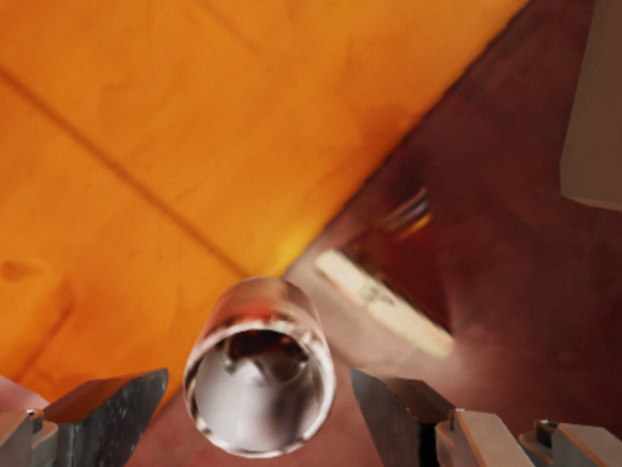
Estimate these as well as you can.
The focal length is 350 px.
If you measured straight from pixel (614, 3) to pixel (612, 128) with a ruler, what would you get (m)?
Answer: It's about 0.052 m.
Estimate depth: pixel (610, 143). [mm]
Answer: Estimated at 142 mm.
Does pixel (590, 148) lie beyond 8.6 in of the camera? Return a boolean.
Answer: false
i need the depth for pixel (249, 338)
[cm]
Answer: Roughly 15.4 cm.
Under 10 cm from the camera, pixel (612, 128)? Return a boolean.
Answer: false
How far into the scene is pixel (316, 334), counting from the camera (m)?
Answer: Somewhere near 0.125 m.
